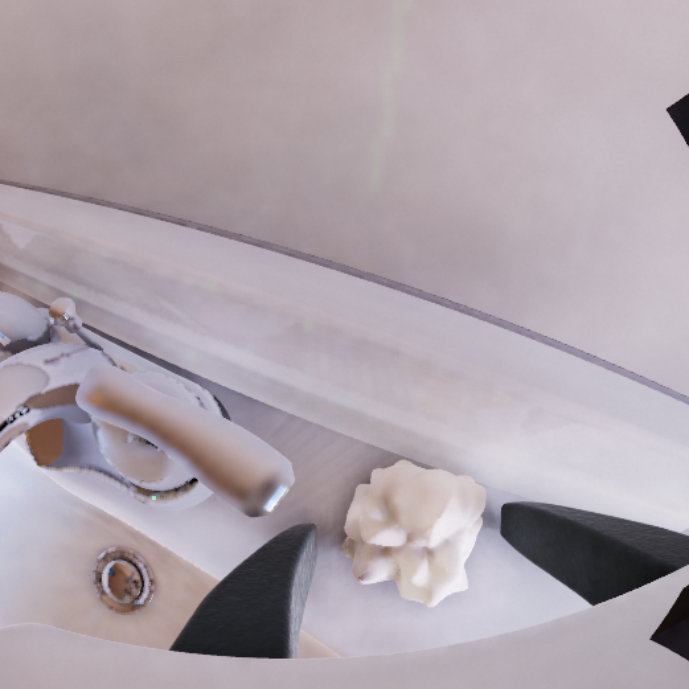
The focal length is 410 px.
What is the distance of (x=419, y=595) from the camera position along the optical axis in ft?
0.40

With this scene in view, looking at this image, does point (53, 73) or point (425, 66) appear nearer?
point (425, 66)

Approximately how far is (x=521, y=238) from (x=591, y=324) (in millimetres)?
37

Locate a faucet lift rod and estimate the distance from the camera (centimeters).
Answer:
[68, 319], 13.5 centimeters

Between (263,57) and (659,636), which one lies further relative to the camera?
(263,57)

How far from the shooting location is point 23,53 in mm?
81

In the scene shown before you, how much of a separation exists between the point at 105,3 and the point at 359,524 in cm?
17.8

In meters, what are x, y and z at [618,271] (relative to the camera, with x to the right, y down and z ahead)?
(0.068, -0.018, 0.087)

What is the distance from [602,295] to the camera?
0.10m

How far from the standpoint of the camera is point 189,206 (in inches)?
5.05

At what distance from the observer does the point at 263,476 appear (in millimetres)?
86

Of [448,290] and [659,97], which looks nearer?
[659,97]

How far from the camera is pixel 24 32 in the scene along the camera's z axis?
0.241 ft

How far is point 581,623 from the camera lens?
0.05 metres

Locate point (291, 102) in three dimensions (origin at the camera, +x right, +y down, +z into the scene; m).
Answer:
(-0.011, -0.055, 0.082)

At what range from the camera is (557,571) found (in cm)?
11.2

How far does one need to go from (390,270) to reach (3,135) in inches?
6.98

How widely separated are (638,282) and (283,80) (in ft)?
0.32
